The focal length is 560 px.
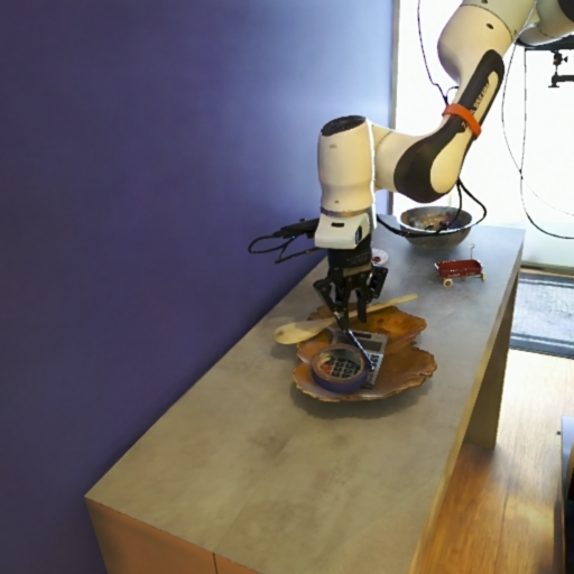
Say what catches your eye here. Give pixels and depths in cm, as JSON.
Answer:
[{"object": "blue tape roll", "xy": [349, 382], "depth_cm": 89.2}, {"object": "red wagon", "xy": [472, 264], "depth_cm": 128.2}, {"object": "long wooden spoon", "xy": [288, 331], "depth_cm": 103.9}]

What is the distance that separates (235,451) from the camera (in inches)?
33.07

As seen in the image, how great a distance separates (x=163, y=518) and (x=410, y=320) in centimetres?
56.1

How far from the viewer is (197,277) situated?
37.72 inches

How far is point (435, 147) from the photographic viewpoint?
801 millimetres

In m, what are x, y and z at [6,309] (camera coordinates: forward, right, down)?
(0.619, -0.310, 0.025)

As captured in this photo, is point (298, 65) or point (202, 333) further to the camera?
point (298, 65)

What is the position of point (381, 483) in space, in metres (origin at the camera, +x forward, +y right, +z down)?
(0.766, 0.130, 0.269)

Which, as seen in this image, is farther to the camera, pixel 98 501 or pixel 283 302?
pixel 283 302

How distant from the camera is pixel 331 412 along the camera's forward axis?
2.971ft

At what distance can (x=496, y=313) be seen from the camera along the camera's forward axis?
1145 mm

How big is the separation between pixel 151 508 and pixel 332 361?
0.383 meters

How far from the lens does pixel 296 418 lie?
896mm

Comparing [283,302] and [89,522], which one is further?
[283,302]

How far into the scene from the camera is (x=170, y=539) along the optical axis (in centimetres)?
72.2

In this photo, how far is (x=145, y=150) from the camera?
2.583ft

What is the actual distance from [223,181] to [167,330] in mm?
281

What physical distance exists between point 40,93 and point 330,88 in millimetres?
875
